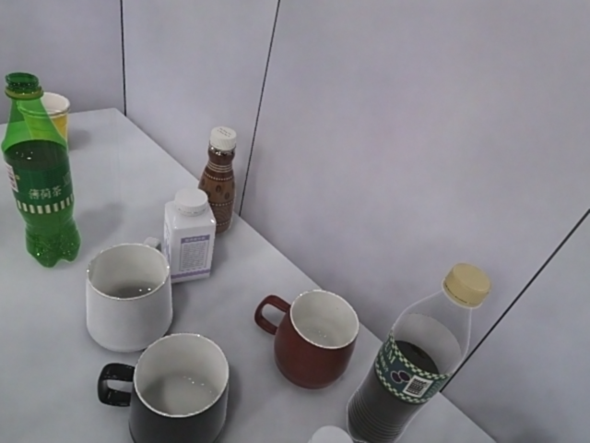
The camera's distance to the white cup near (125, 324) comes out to 0.437 metres.
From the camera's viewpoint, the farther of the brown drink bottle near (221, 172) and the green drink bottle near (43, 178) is the brown drink bottle.
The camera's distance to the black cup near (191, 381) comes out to 0.454 metres.
